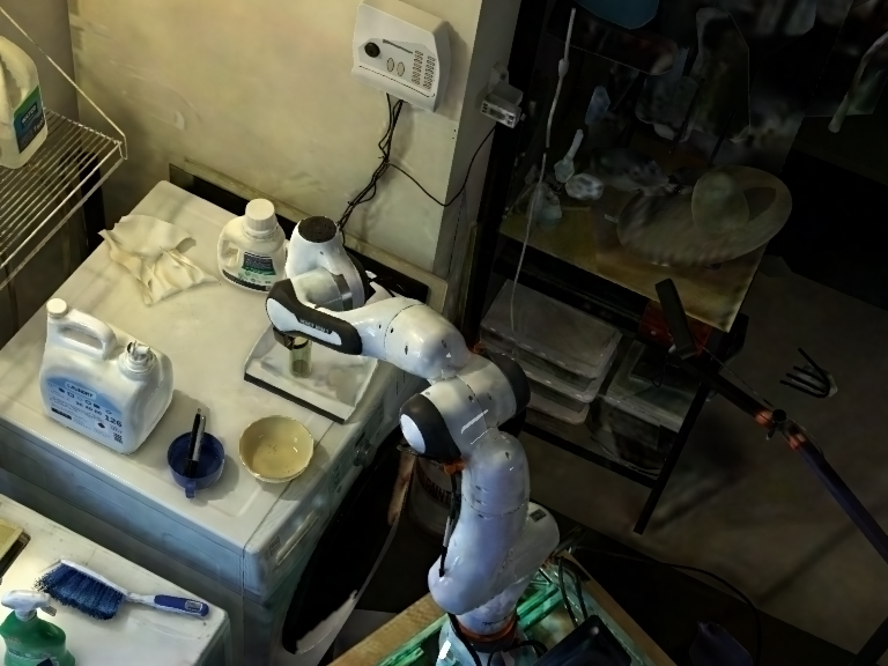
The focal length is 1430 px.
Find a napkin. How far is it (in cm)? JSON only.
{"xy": [176, 266], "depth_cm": 299.1}
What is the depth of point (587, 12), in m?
2.869
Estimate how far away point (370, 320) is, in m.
2.321
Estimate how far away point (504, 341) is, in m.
3.625
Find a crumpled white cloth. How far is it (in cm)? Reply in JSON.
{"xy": [147, 242], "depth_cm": 302.4}
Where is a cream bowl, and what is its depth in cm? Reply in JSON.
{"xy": [274, 441], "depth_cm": 278.0}
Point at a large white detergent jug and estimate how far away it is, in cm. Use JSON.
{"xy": [119, 409], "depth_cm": 262.7}
